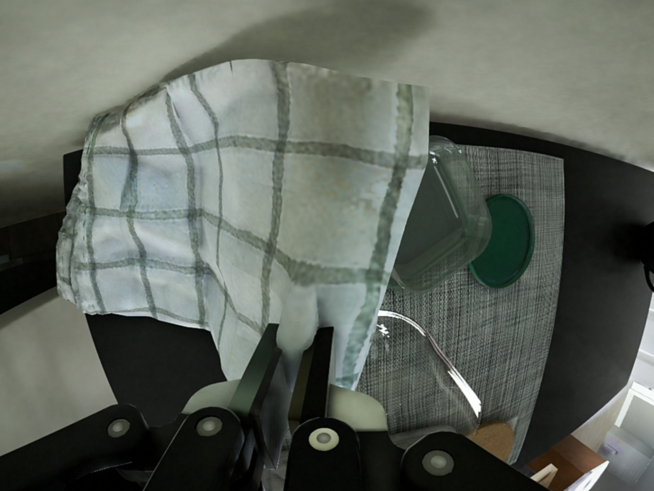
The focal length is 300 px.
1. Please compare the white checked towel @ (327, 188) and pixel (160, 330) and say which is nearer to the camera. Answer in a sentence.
From the camera's viewpoint, the closer of the white checked towel @ (327, 188) and pixel (160, 330) is the white checked towel @ (327, 188).
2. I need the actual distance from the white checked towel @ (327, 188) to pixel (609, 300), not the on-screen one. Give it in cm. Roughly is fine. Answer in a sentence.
The white checked towel @ (327, 188) and pixel (609, 300) sit about 49 cm from each other.
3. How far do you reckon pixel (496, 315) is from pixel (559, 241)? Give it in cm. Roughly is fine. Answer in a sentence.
Taking depth into account, pixel (496, 315) and pixel (559, 241) are 11 cm apart.
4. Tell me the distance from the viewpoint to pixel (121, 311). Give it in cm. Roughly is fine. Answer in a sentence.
From the look of it, pixel (121, 311) is 17 cm from the camera.
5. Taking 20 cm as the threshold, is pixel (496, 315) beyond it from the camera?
yes
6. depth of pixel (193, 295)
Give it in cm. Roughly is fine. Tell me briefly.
Pixel (193, 295) has a depth from the camera of 17 cm.
